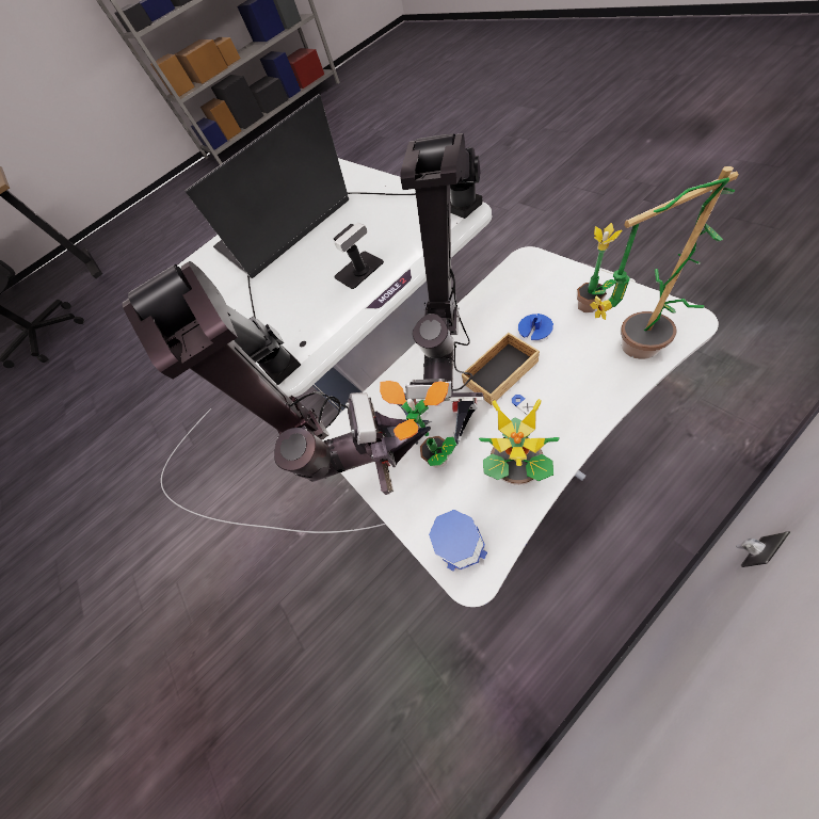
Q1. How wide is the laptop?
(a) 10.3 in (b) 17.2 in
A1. (a) 10.3 in

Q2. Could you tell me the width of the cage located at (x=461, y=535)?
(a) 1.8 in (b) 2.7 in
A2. (b) 2.7 in

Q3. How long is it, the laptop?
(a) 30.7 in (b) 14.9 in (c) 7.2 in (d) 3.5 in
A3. (b) 14.9 in

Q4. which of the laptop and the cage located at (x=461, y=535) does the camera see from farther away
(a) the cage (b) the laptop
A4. (b) the laptop

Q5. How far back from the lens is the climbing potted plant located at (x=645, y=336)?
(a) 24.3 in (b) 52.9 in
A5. (a) 24.3 in

